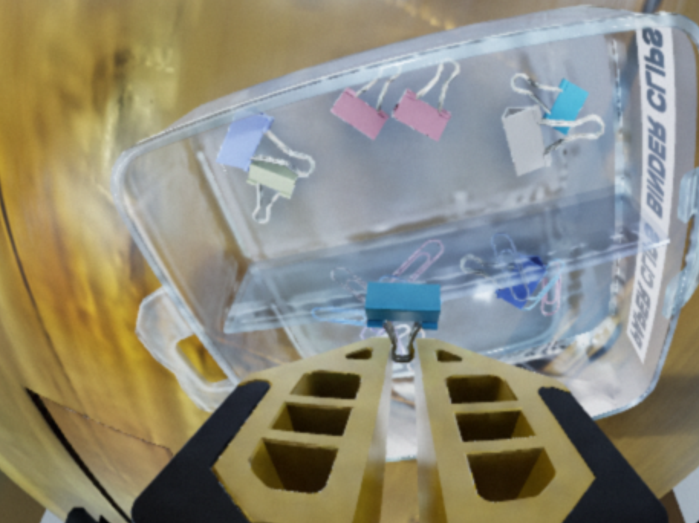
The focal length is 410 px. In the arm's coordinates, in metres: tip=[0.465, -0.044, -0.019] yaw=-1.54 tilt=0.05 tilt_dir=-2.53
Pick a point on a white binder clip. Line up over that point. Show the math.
White binder clip: at (520, 141)
Spot straight below the gripper: (399, 256)
Error right in the image ~ 0.035 m
Error up in the image ~ 0.037 m
Image right, in the arm's axes = (cos(yaw), sin(yaw)) = (cos(-1.54), sin(-1.54)) = (0.031, -1.000)
Image up, in the arm's axes = (-sin(yaw), cos(yaw)) = (1.000, 0.031)
Move = error right * image right + error up * image up = 0.035 * (0.031, -1.000) + 0.037 * (1.000, 0.031) = (0.038, -0.034) m
Goal = tip + move = (0.465, -0.044) + (0.038, -0.034) = (0.503, -0.078) m
Length of the move = sqrt(0.038**2 + (-0.034)**2) = 0.051 m
Lined up to begin with (within 0.02 m)? 0.051 >= 0.02, so no
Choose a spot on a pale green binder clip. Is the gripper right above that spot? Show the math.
Pale green binder clip: at (285, 188)
Spot straight below the gripper: (399, 256)
Error right in the image ~ -0.036 m
Error up in the image ~ 0.021 m
Image right, in the arm's axes = (cos(yaw), sin(yaw)) = (cos(-1.54), sin(-1.54)) = (0.031, -1.000)
Image up, in the arm's axes = (-sin(yaw), cos(yaw)) = (1.000, 0.031)
Move = error right * image right + error up * image up = -0.036 * (0.031, -1.000) + 0.021 * (1.000, 0.031) = (0.020, 0.037) m
Goal = tip + move = (0.465, -0.044) + (0.020, 0.037) = (0.485, -0.007) m
Length of the move = sqrt(0.020**2 + 0.037**2) = 0.042 m
Lined up (within 0.02 m)? 0.042 >= 0.02, so no
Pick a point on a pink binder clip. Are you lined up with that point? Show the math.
Pink binder clip: at (354, 113)
Spot straight below the gripper: (399, 256)
Error right in the image ~ -0.014 m
Error up in the image ~ 0.044 m
Image right, in the arm's axes = (cos(yaw), sin(yaw)) = (cos(-1.54), sin(-1.54)) = (0.031, -1.000)
Image up, in the arm's axes = (-sin(yaw), cos(yaw)) = (1.000, 0.031)
Move = error right * image right + error up * image up = -0.014 * (0.031, -1.000) + 0.044 * (1.000, 0.031) = (0.044, 0.015) m
Goal = tip + move = (0.465, -0.044) + (0.044, 0.015) = (0.509, -0.029) m
Length of the move = sqrt(0.044**2 + 0.015**2) = 0.046 m
Lined up (within 0.02 m)? 0.046 >= 0.02, so no
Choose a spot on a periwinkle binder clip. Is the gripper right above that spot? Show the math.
Periwinkle binder clip: at (234, 144)
Spot straight below the gripper: (399, 256)
Error right in the image ~ -0.050 m
Error up in the image ~ 0.038 m
Image right, in the arm's axes = (cos(yaw), sin(yaw)) = (cos(-1.54), sin(-1.54)) = (0.031, -1.000)
Image up, in the arm's axes = (-sin(yaw), cos(yaw)) = (1.000, 0.031)
Move = error right * image right + error up * image up = -0.050 * (0.031, -1.000) + 0.038 * (1.000, 0.031) = (0.036, 0.051) m
Goal = tip + move = (0.465, -0.044) + (0.036, 0.051) = (0.501, 0.007) m
Length of the move = sqrt(0.036**2 + 0.051**2) = 0.062 m
Lined up (within 0.02 m)? 0.062 >= 0.02, so no
